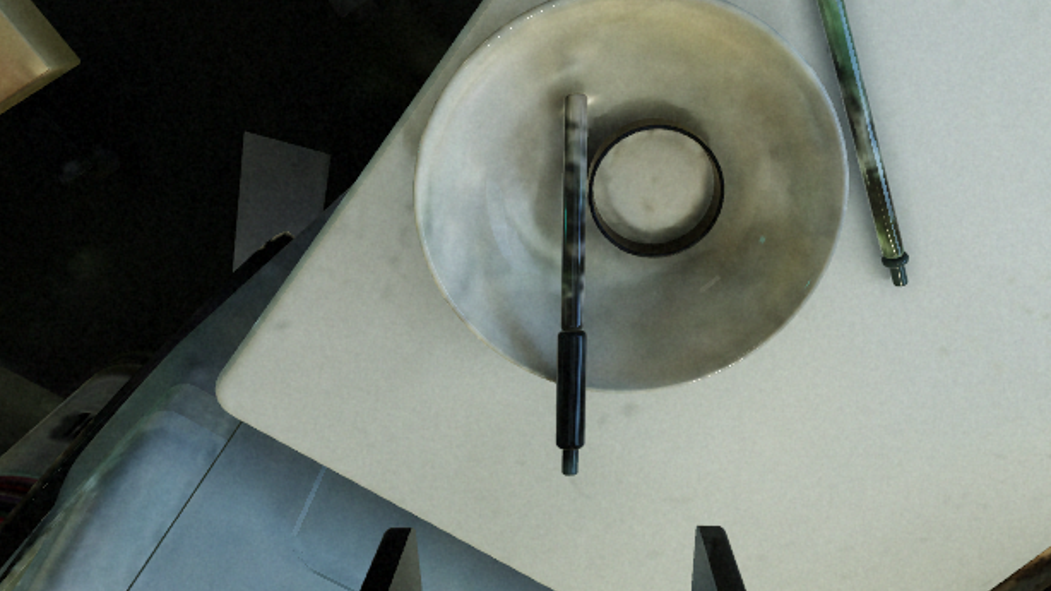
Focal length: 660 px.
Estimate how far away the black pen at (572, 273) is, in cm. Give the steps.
Real size ≈ 13.4 cm
Opposite edges: (571, 475), (573, 92)
Size in the image = √((573 - 571)² + (475 - 92)²) = 383 px
Depth = focal length · real size / size in the image = 660 · 13.4 / 383 = 23.1 cm
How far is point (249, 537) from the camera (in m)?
0.372
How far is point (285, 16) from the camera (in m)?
1.109
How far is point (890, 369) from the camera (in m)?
0.301
